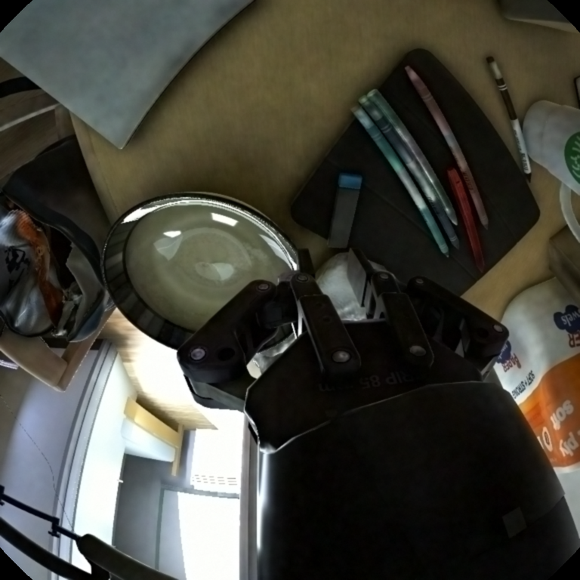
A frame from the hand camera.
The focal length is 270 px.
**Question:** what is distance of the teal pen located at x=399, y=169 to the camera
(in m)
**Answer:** Approx. 0.189 m

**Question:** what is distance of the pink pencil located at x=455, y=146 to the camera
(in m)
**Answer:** Approx. 0.171 m

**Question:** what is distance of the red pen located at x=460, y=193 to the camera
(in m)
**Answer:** Approx. 0.198 m

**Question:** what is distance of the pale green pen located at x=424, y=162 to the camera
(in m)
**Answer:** Approx. 0.183 m

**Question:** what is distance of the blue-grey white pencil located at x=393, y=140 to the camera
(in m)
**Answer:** Approx. 0.173 m

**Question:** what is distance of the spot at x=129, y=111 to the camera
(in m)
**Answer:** Approx. 0.147 m

